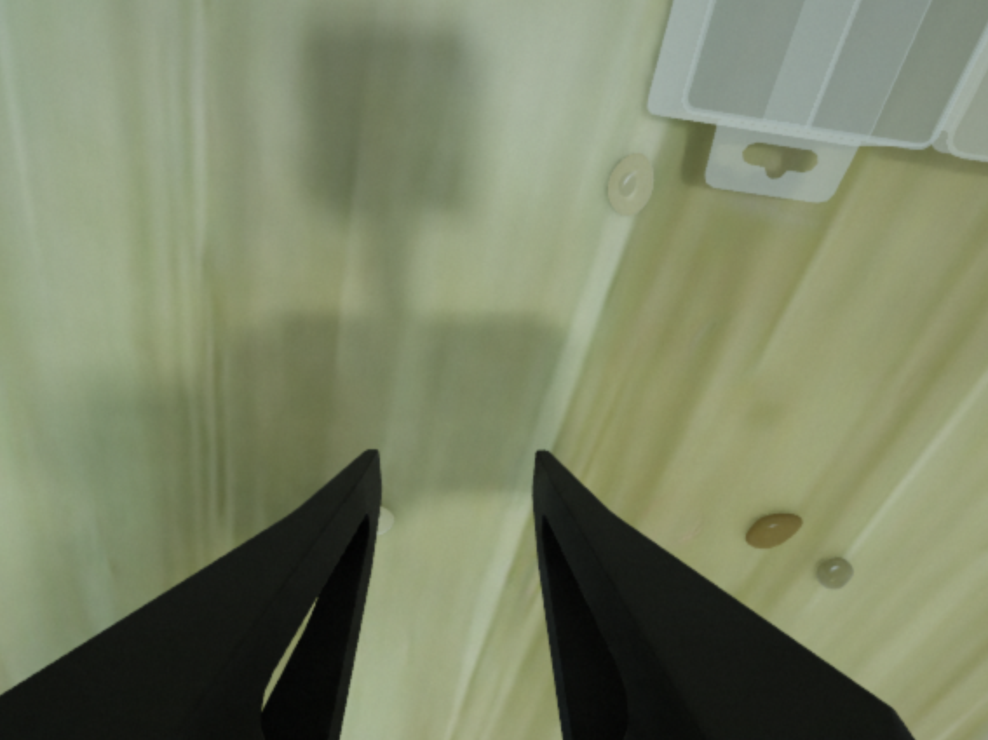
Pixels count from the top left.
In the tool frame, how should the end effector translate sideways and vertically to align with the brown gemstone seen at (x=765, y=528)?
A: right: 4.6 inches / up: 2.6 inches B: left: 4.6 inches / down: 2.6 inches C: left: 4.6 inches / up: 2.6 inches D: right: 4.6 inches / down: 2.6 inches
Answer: D
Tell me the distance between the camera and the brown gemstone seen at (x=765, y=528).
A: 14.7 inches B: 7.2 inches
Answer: B
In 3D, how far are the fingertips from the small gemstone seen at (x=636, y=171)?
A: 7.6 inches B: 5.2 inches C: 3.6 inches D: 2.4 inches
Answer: C
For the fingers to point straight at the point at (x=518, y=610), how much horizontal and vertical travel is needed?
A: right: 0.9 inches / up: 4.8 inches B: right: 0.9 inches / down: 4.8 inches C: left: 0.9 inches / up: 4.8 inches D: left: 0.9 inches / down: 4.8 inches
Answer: B
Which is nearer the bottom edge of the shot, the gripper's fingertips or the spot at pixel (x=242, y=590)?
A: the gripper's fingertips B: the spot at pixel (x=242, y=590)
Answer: B
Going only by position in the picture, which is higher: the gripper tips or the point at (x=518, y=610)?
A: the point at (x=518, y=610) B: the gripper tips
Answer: B
